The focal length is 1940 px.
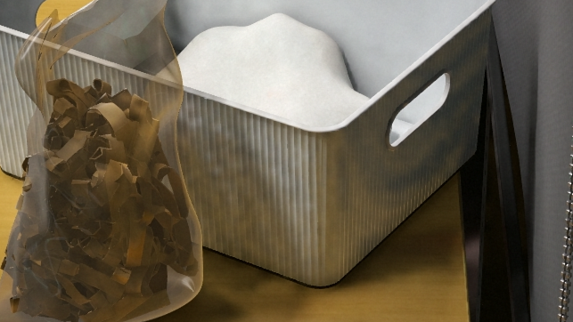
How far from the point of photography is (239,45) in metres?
1.820

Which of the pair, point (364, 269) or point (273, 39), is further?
point (273, 39)

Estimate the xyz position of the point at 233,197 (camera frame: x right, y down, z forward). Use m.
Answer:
(-0.043, 0.030, 1.585)

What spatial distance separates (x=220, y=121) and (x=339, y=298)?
0.577 feet

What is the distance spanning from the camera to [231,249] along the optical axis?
63.78 inches

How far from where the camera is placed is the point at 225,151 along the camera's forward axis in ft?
5.132

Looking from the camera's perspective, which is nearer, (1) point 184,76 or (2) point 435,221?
(2) point 435,221

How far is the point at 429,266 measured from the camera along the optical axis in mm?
1616

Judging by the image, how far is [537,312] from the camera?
157.6cm

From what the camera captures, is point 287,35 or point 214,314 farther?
point 287,35

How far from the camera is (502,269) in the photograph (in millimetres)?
2344

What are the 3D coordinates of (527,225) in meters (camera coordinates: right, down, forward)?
(0.219, 0.059, 1.758)

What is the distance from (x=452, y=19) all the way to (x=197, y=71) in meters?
0.252

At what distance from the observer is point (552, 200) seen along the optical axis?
1.454m

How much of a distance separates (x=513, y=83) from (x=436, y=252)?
35.5cm

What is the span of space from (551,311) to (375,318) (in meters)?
0.171

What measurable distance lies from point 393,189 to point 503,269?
747mm

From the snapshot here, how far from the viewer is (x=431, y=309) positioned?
1.565m

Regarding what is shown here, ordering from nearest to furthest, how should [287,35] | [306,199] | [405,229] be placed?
1. [306,199]
2. [405,229]
3. [287,35]

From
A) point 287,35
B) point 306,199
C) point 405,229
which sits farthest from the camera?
point 287,35

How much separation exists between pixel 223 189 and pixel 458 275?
20.8 centimetres

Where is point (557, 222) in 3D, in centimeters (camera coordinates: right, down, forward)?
(19.6, 4.5, 140.3)

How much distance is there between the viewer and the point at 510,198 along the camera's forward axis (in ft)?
5.999
